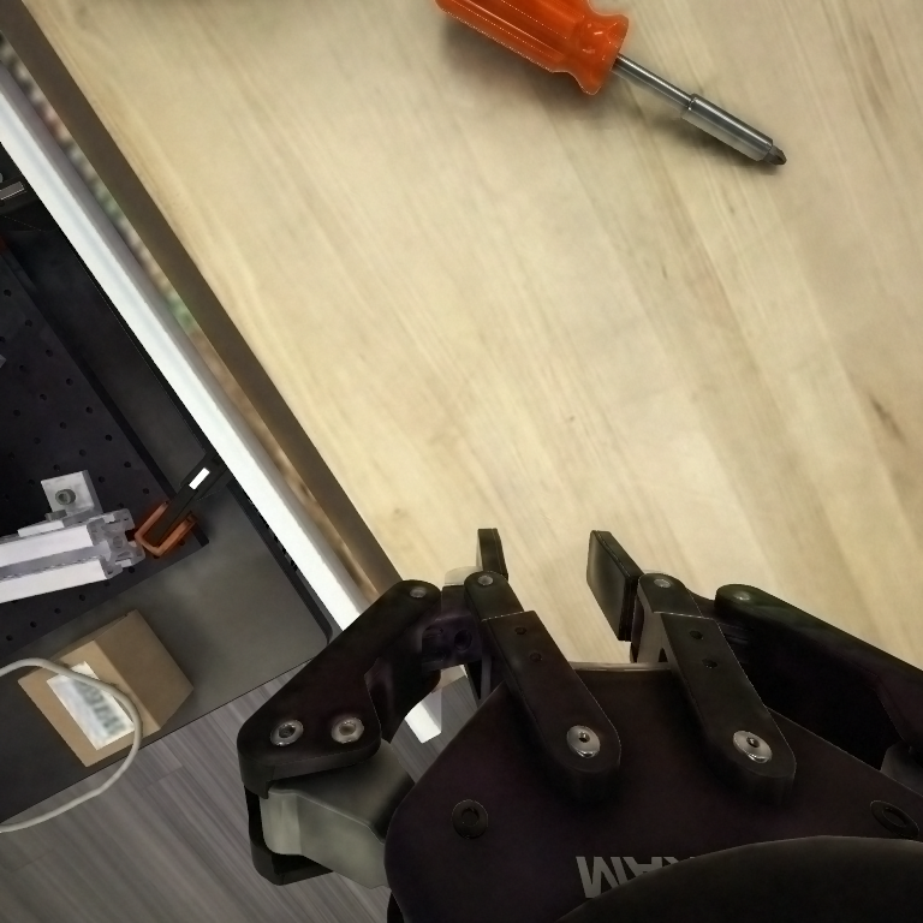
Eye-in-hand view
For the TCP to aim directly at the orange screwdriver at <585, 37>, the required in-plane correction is 2.5 centimeters to the right and 20.9 centimeters up.
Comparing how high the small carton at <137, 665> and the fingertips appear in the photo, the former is lower.
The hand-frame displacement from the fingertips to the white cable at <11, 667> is 38.1 centimeters to the left, 16.6 centimeters down and 14.6 centimeters forward.
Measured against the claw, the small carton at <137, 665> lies left.
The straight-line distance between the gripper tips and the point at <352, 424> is 13.2 centimeters.
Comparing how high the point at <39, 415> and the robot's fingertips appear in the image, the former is higher.
